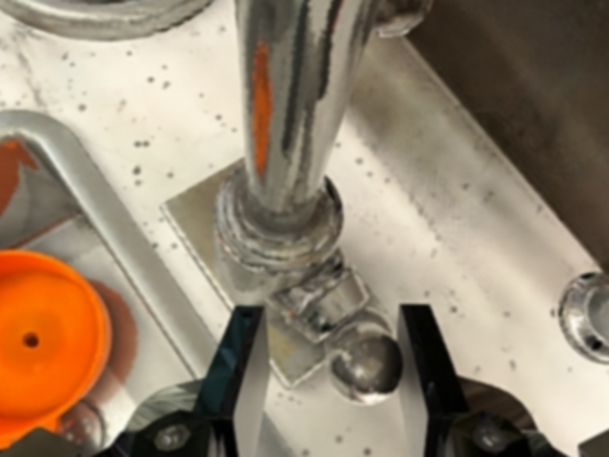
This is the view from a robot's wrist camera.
**Question:** What's the camera depth reading for pixel 178,337?
**Answer:** 173 mm

**Question:** Need the farther of pixel 27,390 and pixel 233,429 from the camera.
**Answer:** Pixel 27,390

**Question:** Judge whether pixel 205,258 lies more than 260 mm away from the camera. Return a boolean.
**Answer:** False

